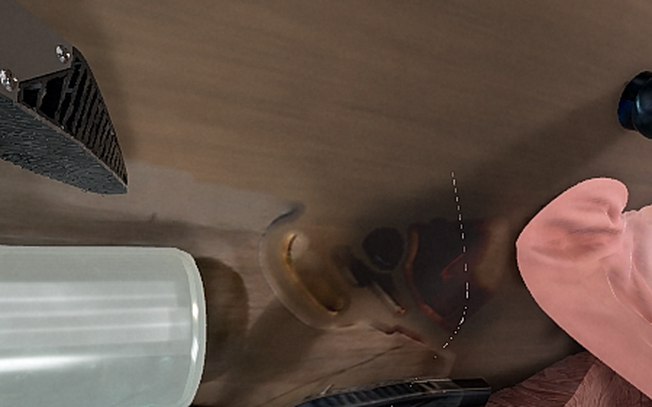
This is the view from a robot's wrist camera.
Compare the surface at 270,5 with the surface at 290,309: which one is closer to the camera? surface at 270,5
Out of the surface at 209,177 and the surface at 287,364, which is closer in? surface at 209,177
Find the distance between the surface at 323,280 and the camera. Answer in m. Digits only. 0.282
